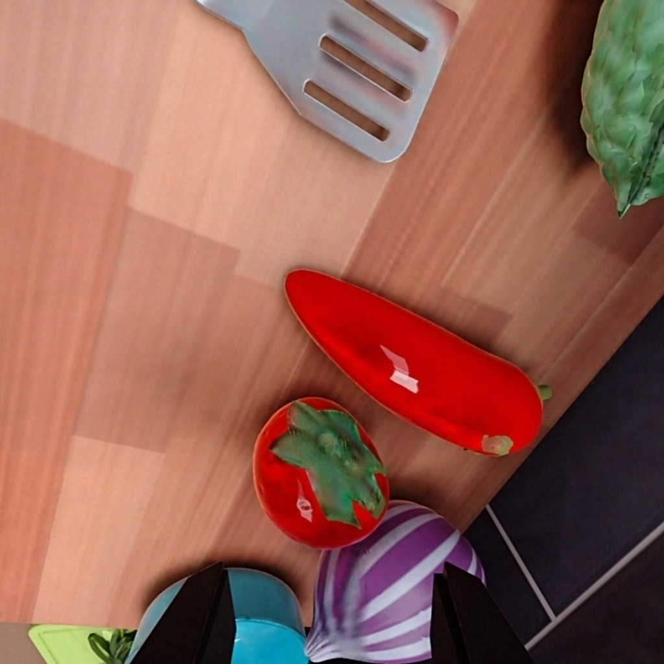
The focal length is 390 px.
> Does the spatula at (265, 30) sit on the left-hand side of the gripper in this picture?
Yes.
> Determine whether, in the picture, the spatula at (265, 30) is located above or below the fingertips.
Above.
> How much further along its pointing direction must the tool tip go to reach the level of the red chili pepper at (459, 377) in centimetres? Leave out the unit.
2.8
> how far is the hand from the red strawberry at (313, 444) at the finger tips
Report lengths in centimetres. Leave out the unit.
3.7
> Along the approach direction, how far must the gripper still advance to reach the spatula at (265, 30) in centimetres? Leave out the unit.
2.7
